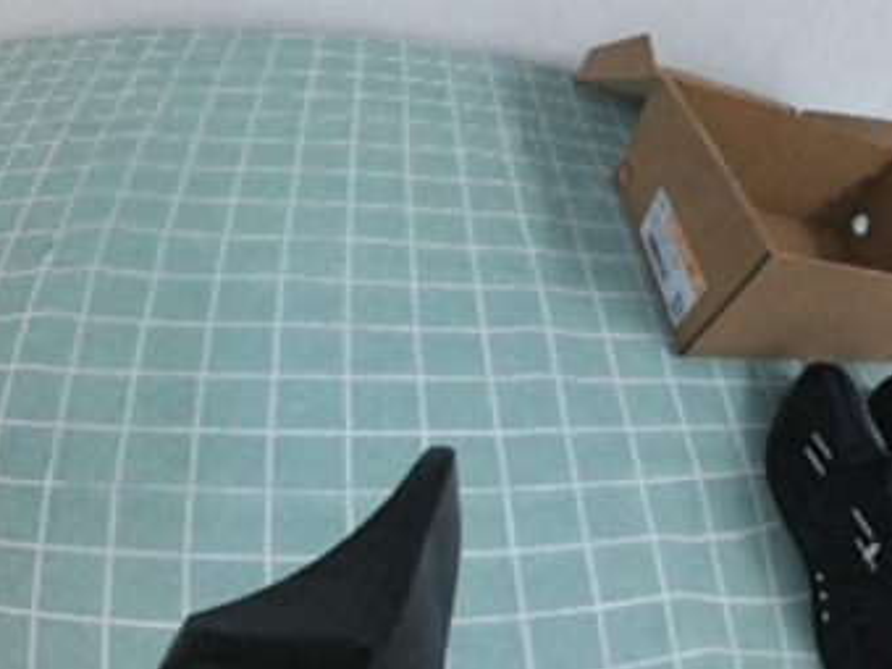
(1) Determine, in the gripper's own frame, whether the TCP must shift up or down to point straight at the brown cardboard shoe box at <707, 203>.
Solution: up
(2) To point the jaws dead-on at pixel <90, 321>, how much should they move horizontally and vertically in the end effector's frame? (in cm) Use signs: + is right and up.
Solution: [-32.6, -3.7]
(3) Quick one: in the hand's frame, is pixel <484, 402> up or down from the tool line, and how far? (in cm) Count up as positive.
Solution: -10.6
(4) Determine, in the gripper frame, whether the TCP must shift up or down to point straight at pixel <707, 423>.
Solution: down
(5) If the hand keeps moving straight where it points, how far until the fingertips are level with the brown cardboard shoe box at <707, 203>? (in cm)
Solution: 32.3
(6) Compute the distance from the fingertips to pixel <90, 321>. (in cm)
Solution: 39.8
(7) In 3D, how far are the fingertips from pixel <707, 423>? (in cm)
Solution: 33.1
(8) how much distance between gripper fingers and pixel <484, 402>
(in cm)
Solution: 27.7
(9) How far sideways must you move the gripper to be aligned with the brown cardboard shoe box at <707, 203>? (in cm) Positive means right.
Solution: +10.8
